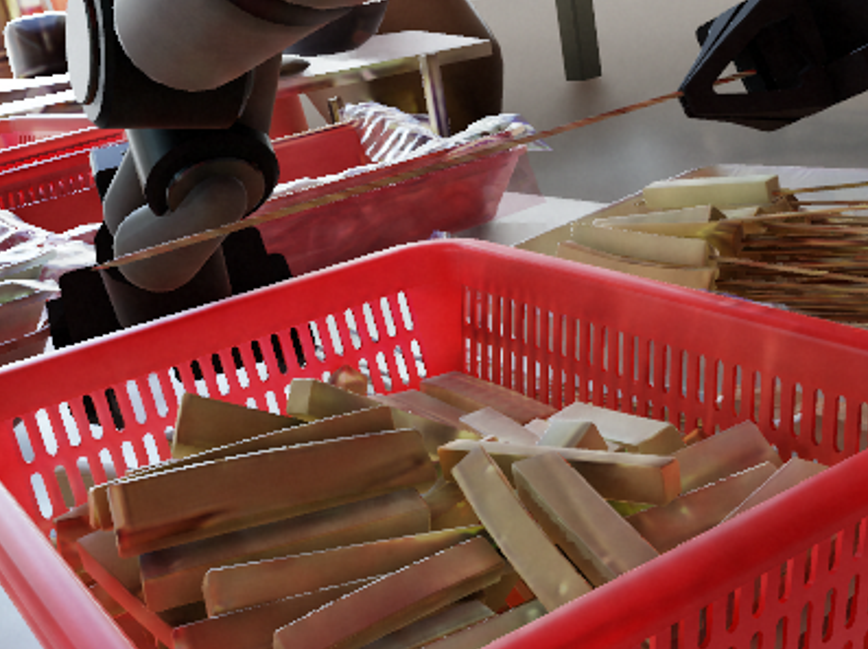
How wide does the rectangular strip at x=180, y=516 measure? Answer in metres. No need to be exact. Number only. 0.02
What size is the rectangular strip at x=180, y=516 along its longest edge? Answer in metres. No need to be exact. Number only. 0.10
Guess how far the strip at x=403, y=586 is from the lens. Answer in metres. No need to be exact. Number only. 0.36
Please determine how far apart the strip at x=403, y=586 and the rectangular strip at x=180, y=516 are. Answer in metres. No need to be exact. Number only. 0.07
